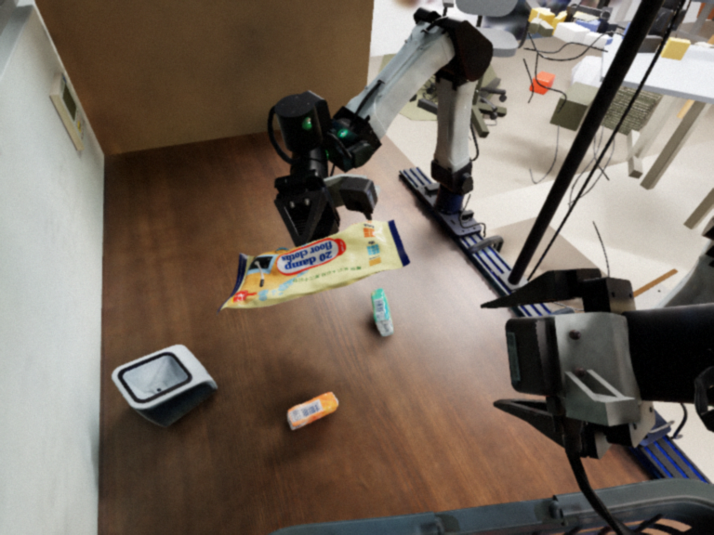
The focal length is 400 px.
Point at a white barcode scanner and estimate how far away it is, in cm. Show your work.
Location: (157, 383)
Edges: (130, 405), (196, 357)
Span in the image = √((196 - 130)² + (405 - 357)²) = 82 px
Actual span ≈ 11.7 cm
Depth = focal length × actual span / span in the image = 400 × 11.7 / 82 = 57.1 cm
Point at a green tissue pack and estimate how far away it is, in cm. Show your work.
Location: (387, 328)
Edges: (376, 289), (386, 336)
Span in the image = √((386 - 376)² + (336 - 289)²) = 48 px
Actual span ≈ 8.8 cm
Depth = focal length × actual span / span in the image = 400 × 8.8 / 48 = 73.3 cm
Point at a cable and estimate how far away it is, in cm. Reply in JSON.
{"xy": [664, 43], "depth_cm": 49.3}
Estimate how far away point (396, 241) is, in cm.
46.2
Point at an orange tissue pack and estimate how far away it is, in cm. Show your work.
Location: (318, 405)
Edges: (288, 420), (336, 398)
Span in the image = √((336 - 288)² + (420 - 398)²) = 53 px
Actual span ≈ 7.7 cm
Depth = focal length × actual span / span in the image = 400 × 7.7 / 53 = 58.1 cm
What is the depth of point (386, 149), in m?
1.210
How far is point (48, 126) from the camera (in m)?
0.735
